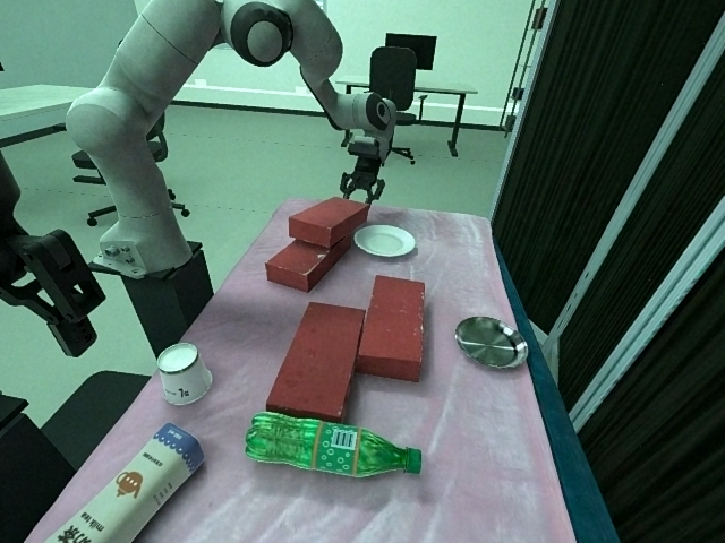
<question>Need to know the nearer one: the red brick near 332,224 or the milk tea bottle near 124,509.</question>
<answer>the milk tea bottle</answer>
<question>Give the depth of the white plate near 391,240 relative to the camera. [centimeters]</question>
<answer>101.7 cm</answer>
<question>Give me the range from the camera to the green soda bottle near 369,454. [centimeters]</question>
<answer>44.8 cm</answer>
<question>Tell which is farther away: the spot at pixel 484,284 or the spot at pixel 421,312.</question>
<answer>the spot at pixel 484,284</answer>
